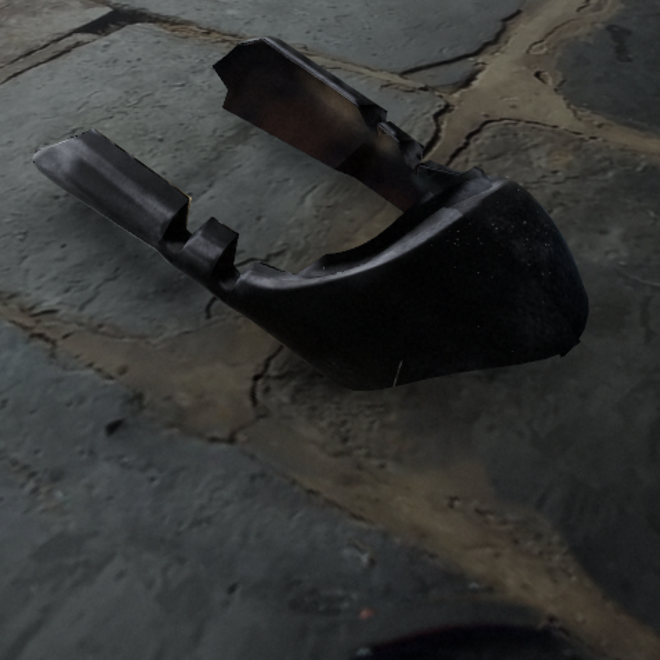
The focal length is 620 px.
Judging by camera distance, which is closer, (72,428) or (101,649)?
(101,649)

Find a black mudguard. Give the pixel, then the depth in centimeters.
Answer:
(519, 290), 47.1 centimeters

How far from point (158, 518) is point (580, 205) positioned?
580mm

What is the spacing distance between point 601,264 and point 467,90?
380 mm

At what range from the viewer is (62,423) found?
480 millimetres

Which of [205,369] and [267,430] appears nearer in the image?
[267,430]

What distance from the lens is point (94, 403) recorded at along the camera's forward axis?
498mm

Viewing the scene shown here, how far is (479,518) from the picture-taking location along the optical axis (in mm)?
456

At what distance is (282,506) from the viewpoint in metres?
0.45

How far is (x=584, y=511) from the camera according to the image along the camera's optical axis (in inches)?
18.52

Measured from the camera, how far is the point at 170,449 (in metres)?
0.47

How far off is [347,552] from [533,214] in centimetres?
29.6

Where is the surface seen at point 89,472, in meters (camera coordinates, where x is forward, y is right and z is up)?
(0.447, -0.190, -0.113)

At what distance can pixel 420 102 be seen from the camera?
92.2 cm

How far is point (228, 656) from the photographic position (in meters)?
0.36

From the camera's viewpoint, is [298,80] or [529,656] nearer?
[529,656]

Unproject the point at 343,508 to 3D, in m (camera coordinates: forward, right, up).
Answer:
(0.449, 0.008, -0.135)

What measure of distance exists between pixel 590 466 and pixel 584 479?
0.01 meters
